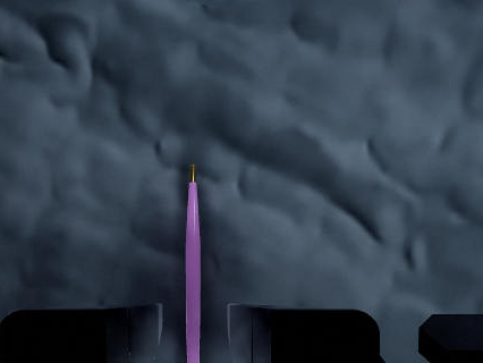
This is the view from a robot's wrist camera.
jaw tips to the pink applicator pen forward along the gripper's axis (cm): 1.9
the pink applicator pen alignment move from the gripper axis (cm; use signs: + is right and up): (-0.2, 2.2)
EE-frame delta to pixel 214,208 (cm; positive means right and up and forward): (1.0, 4.3, 3.1)
camera range to pixel 413,27 (cm): 19.4
pixel 208,116 z-depth (cm): 19.8
left-right and up-down from the gripper axis to pixel 413,27 (cm; count right and up as positive): (11.1, 13.6)
